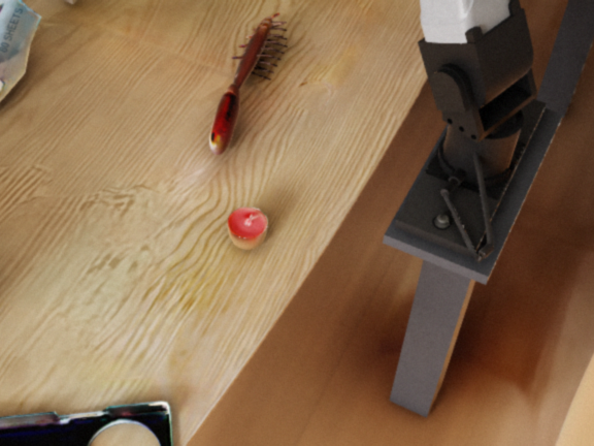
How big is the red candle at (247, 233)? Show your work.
Actual size ≈ 3.9 cm
Endpoints: (247, 206), (247, 249)
Apparent size = 249 - 206 = 43 px
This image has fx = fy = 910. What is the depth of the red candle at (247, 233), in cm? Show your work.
Depth = focal length × actual size / apparent size = 910 × 3.9 / 43 = 82.5 cm
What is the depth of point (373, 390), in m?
1.190
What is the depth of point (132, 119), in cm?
89.9
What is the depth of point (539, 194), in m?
1.405
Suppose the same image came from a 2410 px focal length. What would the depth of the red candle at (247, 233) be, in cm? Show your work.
Depth = focal length × actual size / apparent size = 2410 × 3.9 / 43 = 218.6 cm
